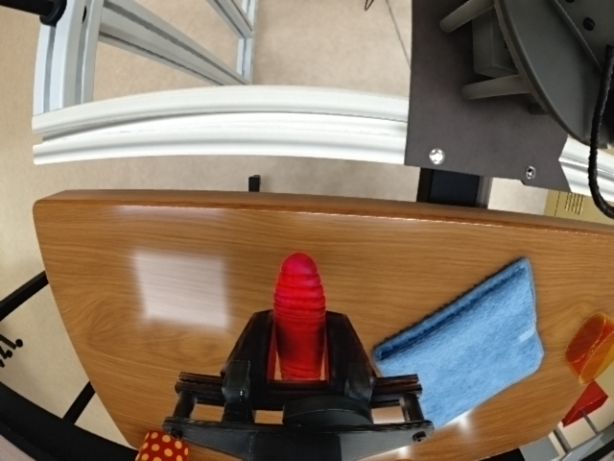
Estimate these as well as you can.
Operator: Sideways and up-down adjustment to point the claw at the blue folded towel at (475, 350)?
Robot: right 144 mm, down 70 mm
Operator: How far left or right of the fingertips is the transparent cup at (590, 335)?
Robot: right 314 mm
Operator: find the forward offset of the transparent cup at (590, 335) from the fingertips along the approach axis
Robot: 25 mm
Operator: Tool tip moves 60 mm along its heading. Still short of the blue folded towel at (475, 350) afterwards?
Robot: no
